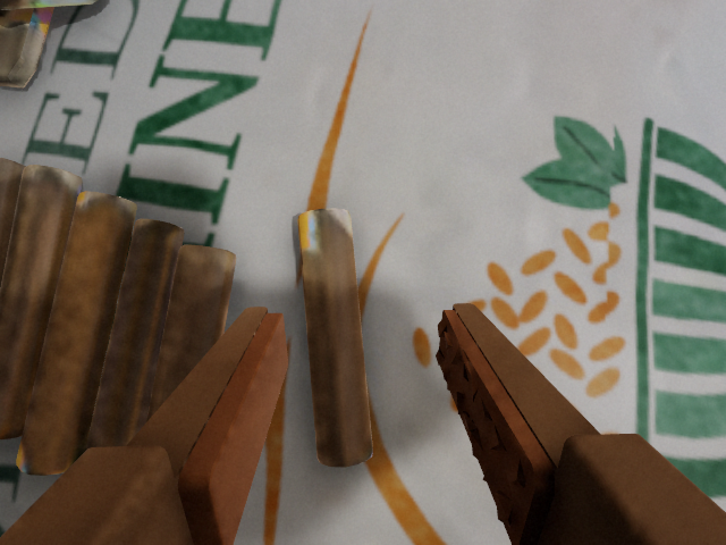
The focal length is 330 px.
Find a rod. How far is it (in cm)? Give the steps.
Location: (347, 417)
Edge pixels: (324, 209), (346, 466)
Apparent span = sqrt((346 - 324)**2 + (466 - 209)**2) = 258 px
Real span ~ 7.5 cm
Depth = focal length * real span / apparent span = 330 * 7.5 / 258 = 9.6 cm
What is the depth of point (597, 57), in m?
0.109
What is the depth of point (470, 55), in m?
0.110
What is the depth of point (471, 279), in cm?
10.5
